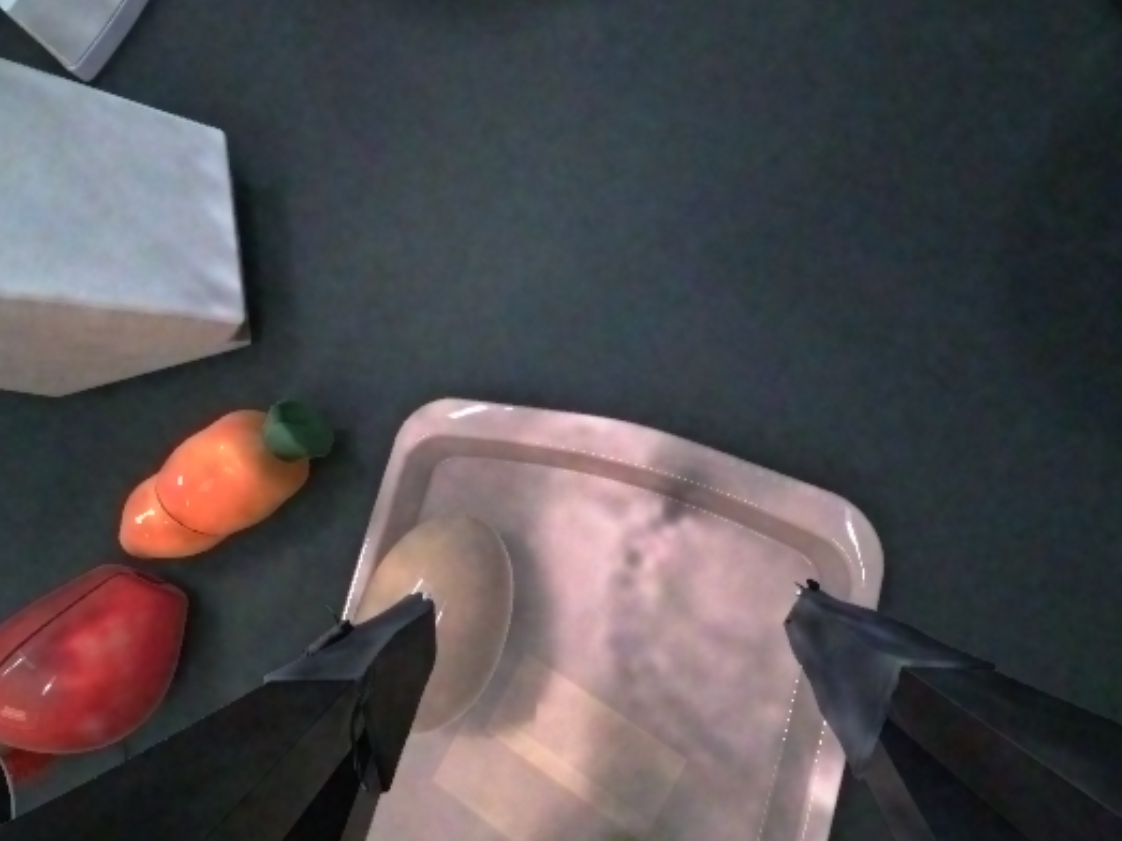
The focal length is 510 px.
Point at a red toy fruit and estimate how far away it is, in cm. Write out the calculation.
Pixel: (86, 676)
Edge pixels: (39, 598), (122, 737)
Size in pixels = √((122 − 39)² + (737 − 598)²) = 162 px
Physical size ≈ 5.1 cm
Depth = focal length × physical size ÷ size in pixels = 510 × 5.1 ÷ 162 = 16.1 cm
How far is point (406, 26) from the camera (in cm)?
19.5
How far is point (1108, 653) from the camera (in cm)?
13.5
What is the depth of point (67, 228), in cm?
14.4
